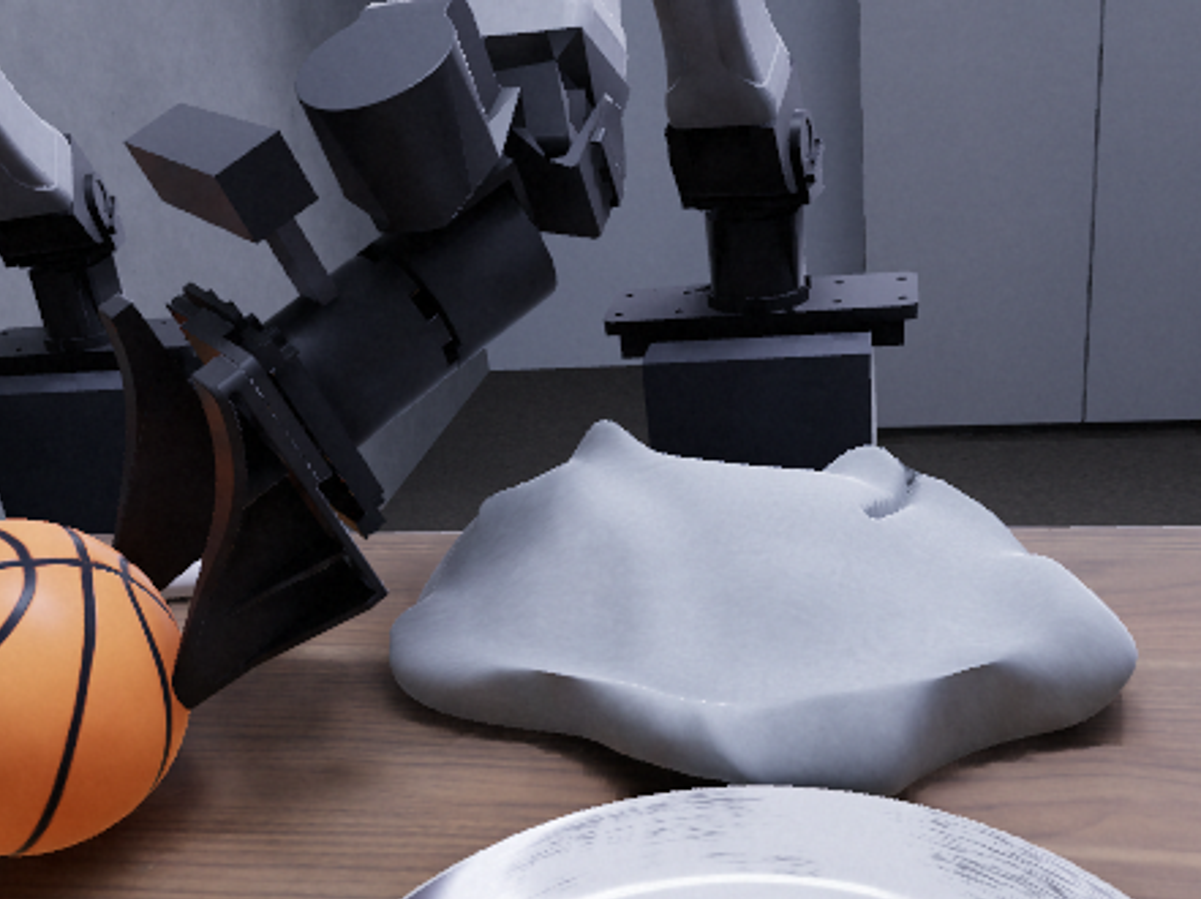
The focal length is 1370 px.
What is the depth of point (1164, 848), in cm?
41.5
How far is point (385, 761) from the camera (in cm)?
51.2
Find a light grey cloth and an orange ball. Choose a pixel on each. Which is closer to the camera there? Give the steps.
Light grey cloth: pixel (693, 636), depth ≈ 48.1 cm
Orange ball: pixel (17, 611), depth ≈ 43.7 cm
Compare the depths: 43.7 < 48.1
Answer: orange ball
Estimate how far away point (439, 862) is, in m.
0.456
